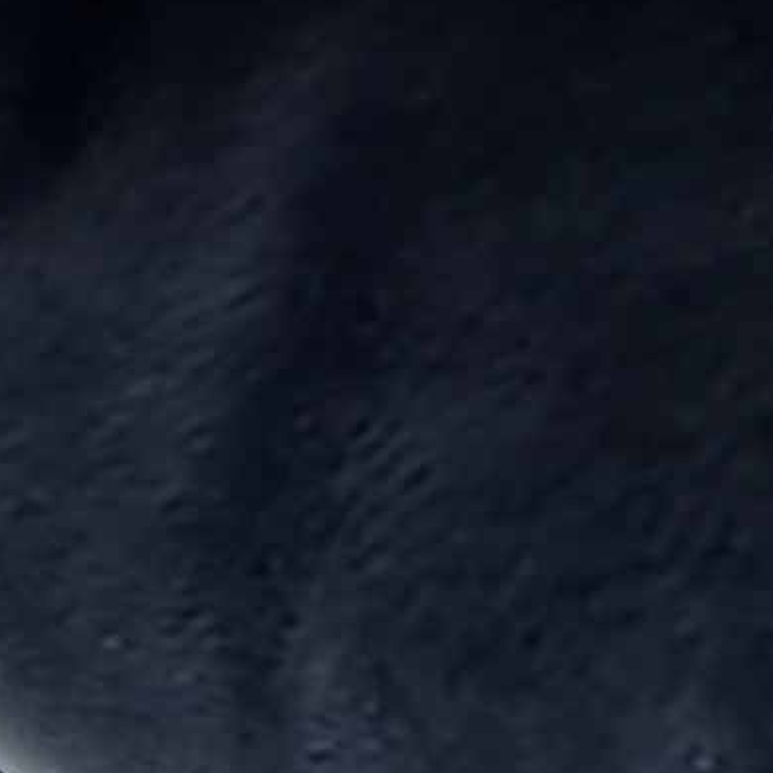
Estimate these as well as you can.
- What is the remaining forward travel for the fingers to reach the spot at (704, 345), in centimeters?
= 5.5
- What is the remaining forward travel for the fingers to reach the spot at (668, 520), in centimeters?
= 4.4
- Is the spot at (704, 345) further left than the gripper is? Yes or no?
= No
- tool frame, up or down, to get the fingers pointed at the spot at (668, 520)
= down
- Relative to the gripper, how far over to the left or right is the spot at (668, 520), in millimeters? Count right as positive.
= +43
